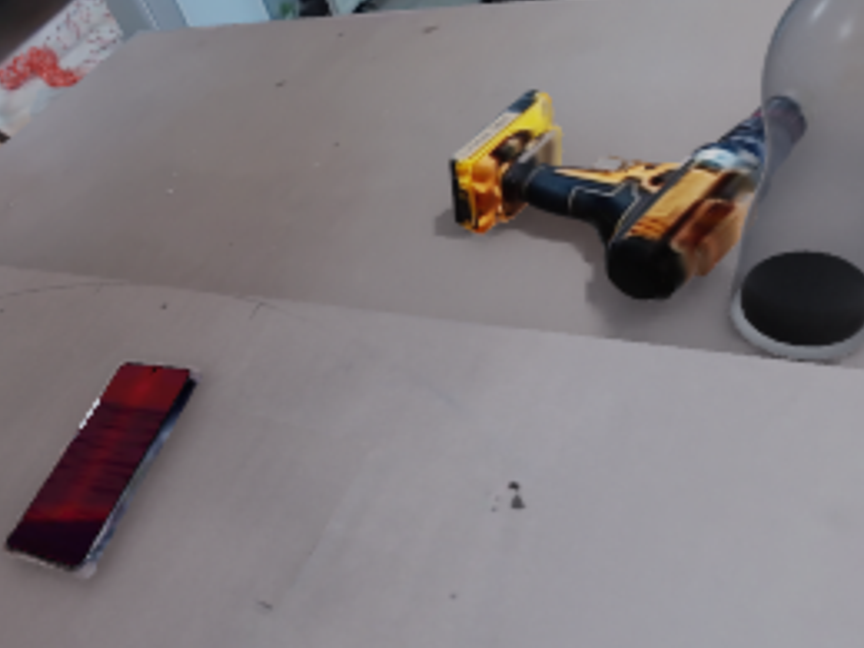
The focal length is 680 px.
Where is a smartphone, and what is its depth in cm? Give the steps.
Pixel: (108, 466)
Endpoints: (44, 564), (157, 362)
Apparent size = sqrt((157 - 44)**2 + (564 - 362)**2) = 231 px
Actual size ~ 16.8 cm
Distance from the camera = focal length * actual size / apparent size = 680 * 16.8 / 231 = 49.5 cm
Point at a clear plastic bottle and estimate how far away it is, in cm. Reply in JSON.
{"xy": [815, 240], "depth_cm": 35.3}
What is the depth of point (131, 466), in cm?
48.8
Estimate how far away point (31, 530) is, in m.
0.48
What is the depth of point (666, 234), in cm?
44.4
